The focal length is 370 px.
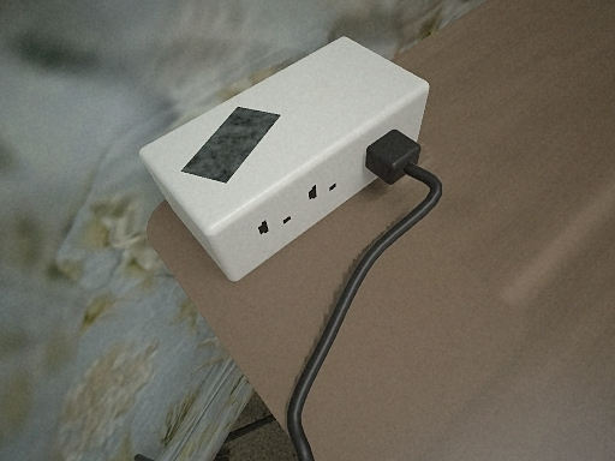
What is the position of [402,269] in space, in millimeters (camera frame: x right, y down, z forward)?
(49, 20, 190)

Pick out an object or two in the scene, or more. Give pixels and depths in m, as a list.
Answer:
- white power box [260,186]: 0.161 m

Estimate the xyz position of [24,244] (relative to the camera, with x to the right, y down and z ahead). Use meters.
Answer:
(-0.138, 0.007, 0.182)

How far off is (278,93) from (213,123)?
0.038m

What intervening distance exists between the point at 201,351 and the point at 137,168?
8.40 inches

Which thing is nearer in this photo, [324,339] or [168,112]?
[324,339]

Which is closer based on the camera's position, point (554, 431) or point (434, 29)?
point (554, 431)

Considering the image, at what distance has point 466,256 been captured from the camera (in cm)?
19.2

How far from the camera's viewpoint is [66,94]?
0.509ft

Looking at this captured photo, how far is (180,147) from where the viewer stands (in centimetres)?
17.8

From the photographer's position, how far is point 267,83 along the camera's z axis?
20.1 centimetres

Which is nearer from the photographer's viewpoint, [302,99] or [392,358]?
[392,358]

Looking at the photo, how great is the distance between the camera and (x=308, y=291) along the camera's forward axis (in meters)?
0.187

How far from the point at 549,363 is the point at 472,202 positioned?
8.8 centimetres

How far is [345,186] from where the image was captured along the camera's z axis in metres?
0.201

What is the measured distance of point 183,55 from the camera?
18.3 centimetres

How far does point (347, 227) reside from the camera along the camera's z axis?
0.678ft

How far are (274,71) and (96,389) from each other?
0.245m
